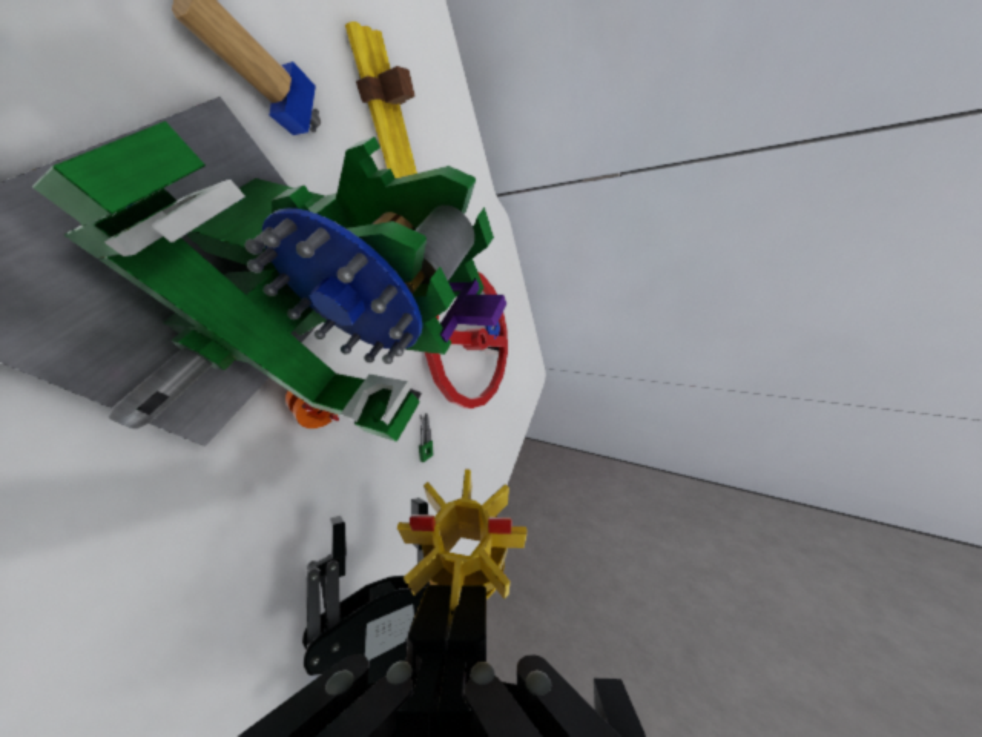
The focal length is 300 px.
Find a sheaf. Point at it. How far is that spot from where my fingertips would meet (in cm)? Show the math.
Where the fingertips would meet: at (457, 611), depth ~ 8.2 cm
Sheaf: at (378, 83), depth ~ 22.2 cm
Forward = object depth - fingertip depth = 22.2 - 8.2 = 14.0 cm
Right of the fingertips ~ -7.5 cm
Down from the fingertips ~ -28.1 cm
Straight-line distance = sqrt(forward**2 + right**2 + down**2) = sqrt(14.0**2 + (-7.5)**2 + (-28.1)**2) = 32.3 cm
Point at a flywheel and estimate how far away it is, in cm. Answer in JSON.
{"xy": [484, 340], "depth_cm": 38.0}
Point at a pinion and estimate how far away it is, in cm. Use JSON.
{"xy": [504, 536], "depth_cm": 8.5}
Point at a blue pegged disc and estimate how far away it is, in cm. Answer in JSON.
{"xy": [296, 238], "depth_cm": 10.7}
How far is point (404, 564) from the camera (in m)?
0.338
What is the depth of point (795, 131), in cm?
28.7
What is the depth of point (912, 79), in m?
0.243
